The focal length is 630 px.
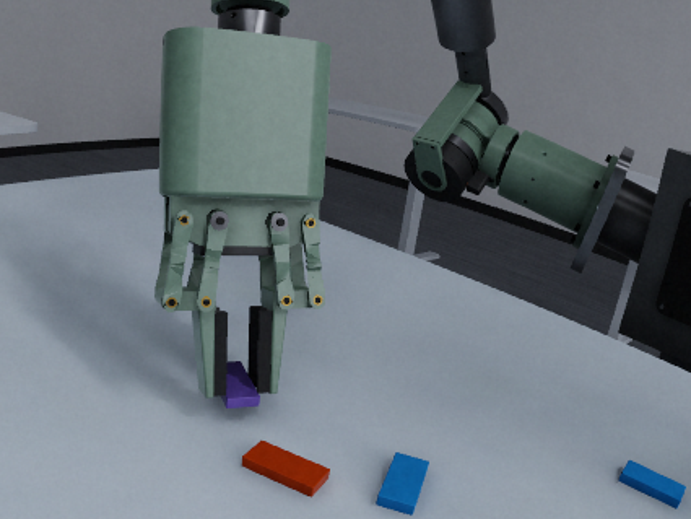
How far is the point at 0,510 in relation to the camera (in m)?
0.25

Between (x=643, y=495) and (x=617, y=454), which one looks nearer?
(x=643, y=495)

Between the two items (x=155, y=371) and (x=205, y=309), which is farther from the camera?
(x=155, y=371)

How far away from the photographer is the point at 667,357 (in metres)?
0.67

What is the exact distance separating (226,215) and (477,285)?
0.41 metres

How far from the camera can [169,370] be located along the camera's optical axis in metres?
0.41

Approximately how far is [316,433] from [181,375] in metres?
0.10

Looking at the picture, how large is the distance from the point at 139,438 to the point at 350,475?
12.1cm

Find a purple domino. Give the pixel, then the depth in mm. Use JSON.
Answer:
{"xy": [236, 389], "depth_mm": 363}

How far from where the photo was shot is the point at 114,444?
0.32 metres

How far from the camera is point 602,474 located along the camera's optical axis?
1.201ft

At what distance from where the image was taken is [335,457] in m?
0.35

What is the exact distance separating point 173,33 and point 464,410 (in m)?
0.30

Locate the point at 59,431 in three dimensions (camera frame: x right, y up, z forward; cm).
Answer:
(-16.2, -9.6, 32.2)

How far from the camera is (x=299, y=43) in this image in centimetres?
34.5

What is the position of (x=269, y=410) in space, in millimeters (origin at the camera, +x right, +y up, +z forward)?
(-47, -95, 384)

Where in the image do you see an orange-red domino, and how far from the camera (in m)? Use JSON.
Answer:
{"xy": [286, 461], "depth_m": 0.325}

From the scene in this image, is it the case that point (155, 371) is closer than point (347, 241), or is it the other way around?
point (155, 371)

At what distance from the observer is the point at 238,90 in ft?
1.09
